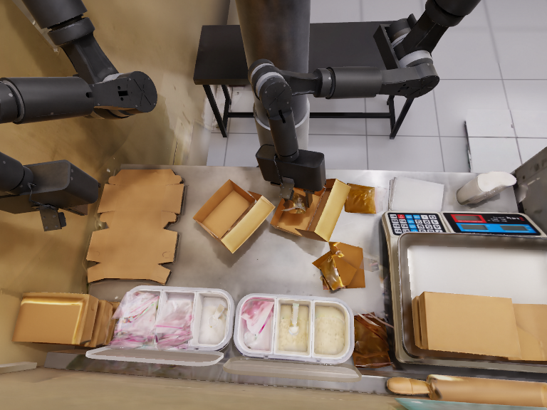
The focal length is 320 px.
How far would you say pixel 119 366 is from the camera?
667 millimetres

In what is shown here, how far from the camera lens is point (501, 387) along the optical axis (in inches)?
22.59

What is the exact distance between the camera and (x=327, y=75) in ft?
1.989

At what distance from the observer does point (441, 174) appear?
0.868 metres

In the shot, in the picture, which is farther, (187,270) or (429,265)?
(187,270)

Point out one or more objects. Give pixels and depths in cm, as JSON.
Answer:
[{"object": "flattened brown cardboard boxes", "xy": [141, 250], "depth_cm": 83.2}]

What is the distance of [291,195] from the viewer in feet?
2.332

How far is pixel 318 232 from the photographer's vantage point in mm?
696

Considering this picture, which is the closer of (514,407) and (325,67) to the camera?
(514,407)

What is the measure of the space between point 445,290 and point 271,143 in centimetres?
65.4

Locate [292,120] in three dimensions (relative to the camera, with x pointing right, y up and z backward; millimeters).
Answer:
(35, 156, -601)

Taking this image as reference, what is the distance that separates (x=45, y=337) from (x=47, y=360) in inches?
3.28

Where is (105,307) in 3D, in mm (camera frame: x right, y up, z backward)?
(-364, -222, -704)

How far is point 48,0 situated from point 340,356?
807mm

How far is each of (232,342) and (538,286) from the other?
0.657 meters

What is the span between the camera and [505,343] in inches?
20.89

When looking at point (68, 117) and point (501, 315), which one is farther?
point (501, 315)

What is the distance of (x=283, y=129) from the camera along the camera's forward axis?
60.1 cm
